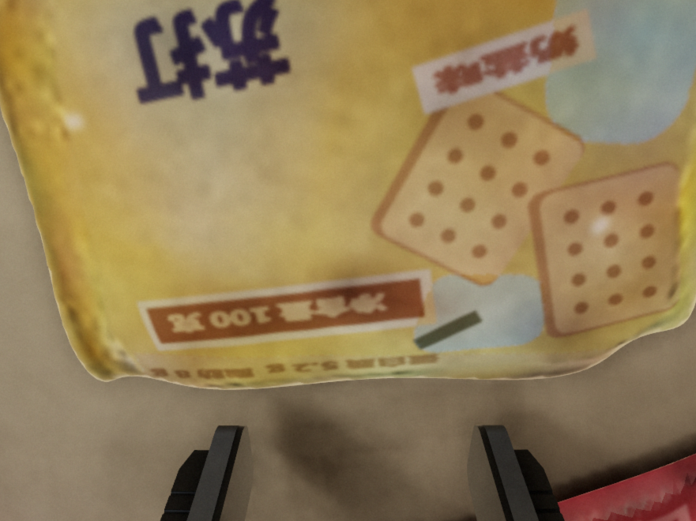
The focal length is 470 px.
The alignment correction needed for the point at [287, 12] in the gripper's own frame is 0.5 inches left and 4.0 inches up.
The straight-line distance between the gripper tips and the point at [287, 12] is 4.1 inches.
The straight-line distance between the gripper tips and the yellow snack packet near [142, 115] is 3.7 inches.
